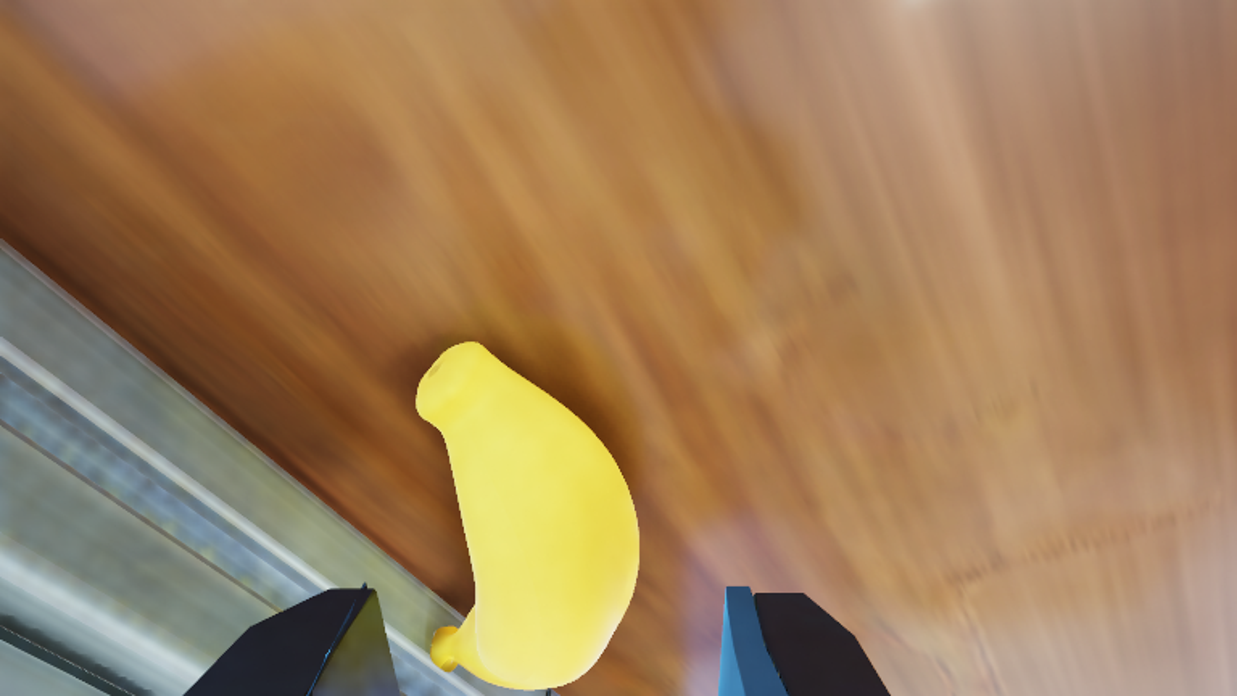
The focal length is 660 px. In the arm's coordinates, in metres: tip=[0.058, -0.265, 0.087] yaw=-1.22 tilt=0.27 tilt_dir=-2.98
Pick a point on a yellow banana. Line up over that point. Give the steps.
Yellow banana: at (567, 566)
Spot straight below the gripper: (565, 565)
Offset right in the picture ≈ 0.000 m
Offset up in the picture ≈ 0.000 m
Picture right, in the arm's axes = (cos(yaw), sin(yaw)) = (cos(-1.22), sin(-1.22)) = (0.344, -0.939)
Picture up, in the arm's axes = (-sin(yaw), cos(yaw)) = (0.939, 0.344)
Move = offset right × picture right + offset up × picture up = 0.000 × (0.344, -0.939) + 0.000 × (0.939, 0.344) = (0.000, 0.000) m
Goal = tip + move = (0.058, -0.265) + (0.000, 0.000) = (0.058, -0.265) m
Length of the move = √(0.000² + 0.000²) = 0.000 m
Lined up already (within 0.02 m)? 0.000 < 0.02, so yes
